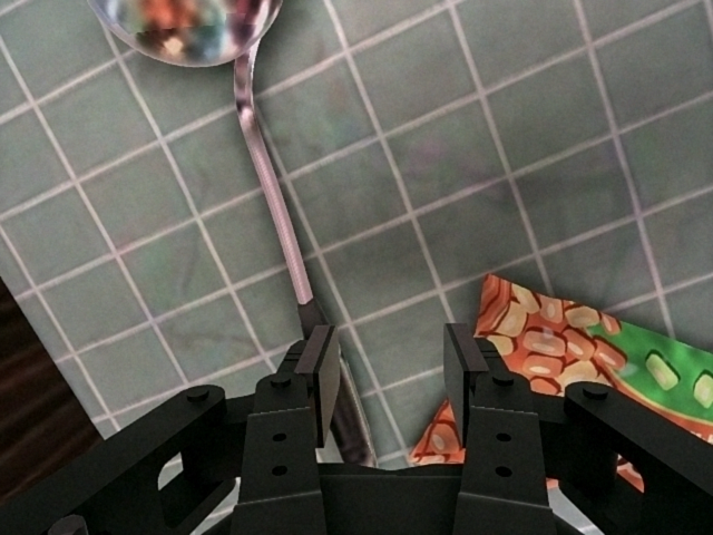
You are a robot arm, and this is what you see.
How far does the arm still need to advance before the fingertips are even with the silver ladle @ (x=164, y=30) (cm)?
2.0
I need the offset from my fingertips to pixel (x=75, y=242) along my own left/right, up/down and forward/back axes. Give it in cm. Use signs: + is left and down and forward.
15.8, -2.0, 8.0
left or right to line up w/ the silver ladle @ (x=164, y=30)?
left
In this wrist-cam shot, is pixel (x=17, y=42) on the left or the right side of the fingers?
left
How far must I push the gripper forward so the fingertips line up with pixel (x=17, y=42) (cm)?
8.1
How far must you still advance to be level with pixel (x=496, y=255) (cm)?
8.0
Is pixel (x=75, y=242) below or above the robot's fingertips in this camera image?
above
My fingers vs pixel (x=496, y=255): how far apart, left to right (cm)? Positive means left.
-5.0
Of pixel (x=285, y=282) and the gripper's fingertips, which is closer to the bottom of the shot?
the gripper's fingertips
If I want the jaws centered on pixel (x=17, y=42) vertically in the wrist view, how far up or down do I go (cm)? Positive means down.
-11.2
